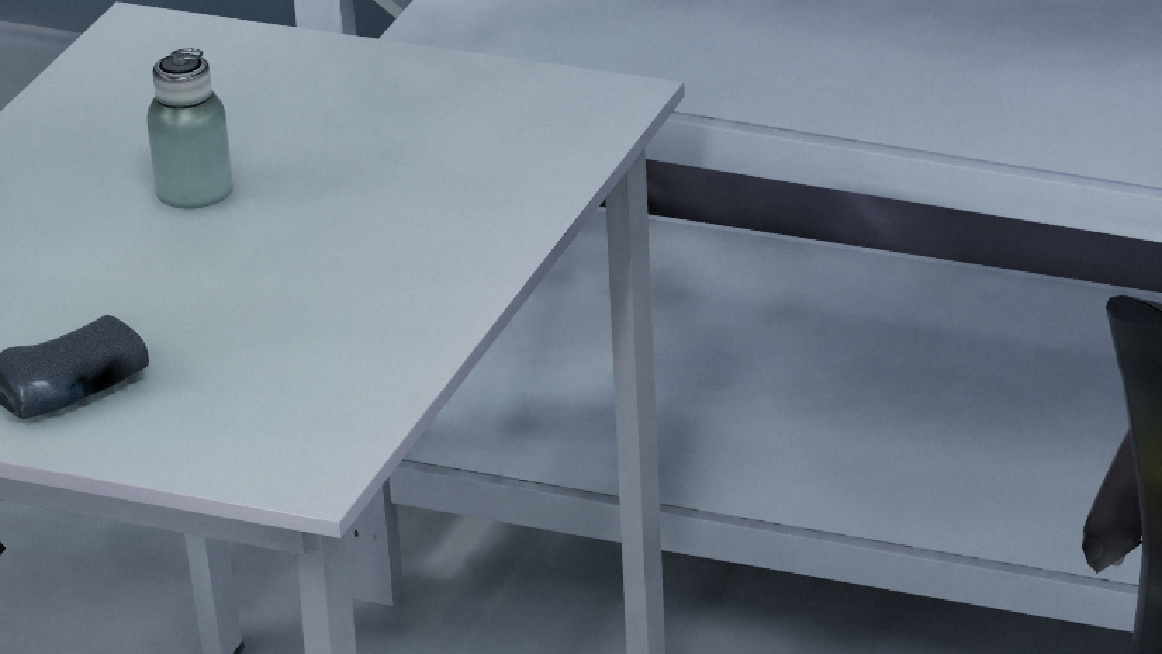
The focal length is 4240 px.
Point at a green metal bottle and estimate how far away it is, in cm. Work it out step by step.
Location: (197, 170)
Edges: (150, 155), (229, 147)
Size in pixels = √((229 - 150)² + (155 - 147)²) = 79 px
Actual size ≈ 7.2 cm
Depth = focal length · actual size / size in pixels = 4240 · 7.2 / 79 = 386.4 cm
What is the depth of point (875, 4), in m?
4.430
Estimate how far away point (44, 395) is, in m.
3.563
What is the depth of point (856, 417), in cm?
465.3
